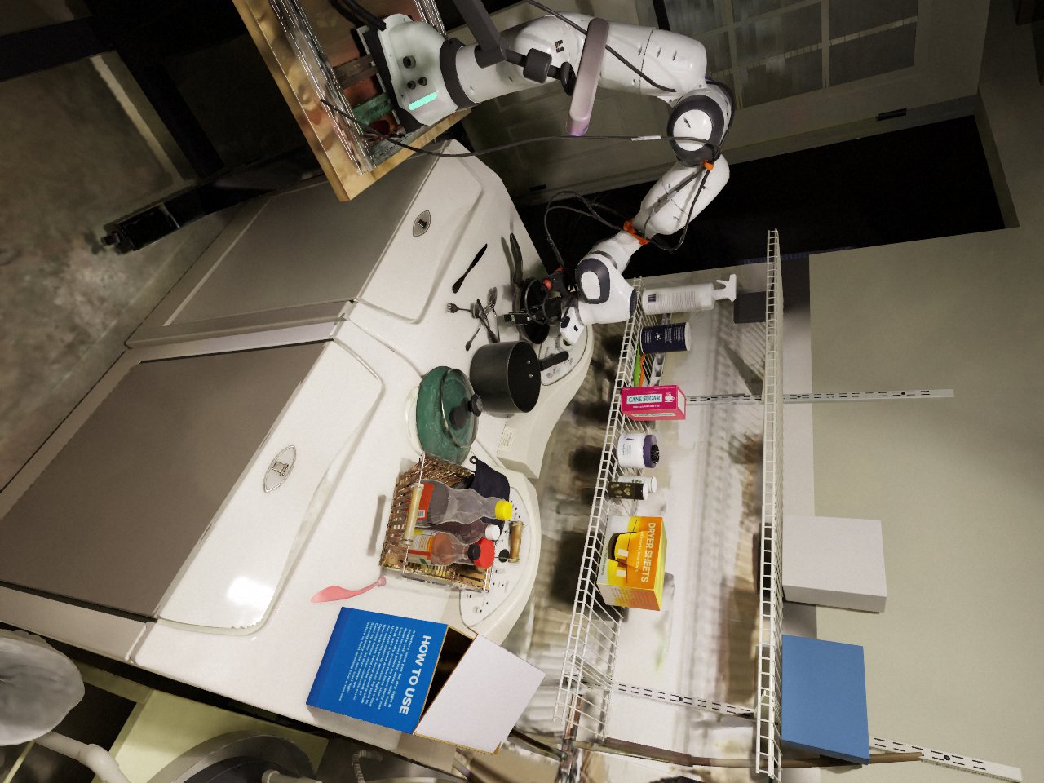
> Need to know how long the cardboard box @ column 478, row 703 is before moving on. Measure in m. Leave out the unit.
0.38
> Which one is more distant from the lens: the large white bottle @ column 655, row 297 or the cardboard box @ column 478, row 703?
large white bottle
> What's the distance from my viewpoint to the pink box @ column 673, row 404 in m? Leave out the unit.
1.47
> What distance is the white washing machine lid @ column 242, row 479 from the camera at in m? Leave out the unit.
0.97
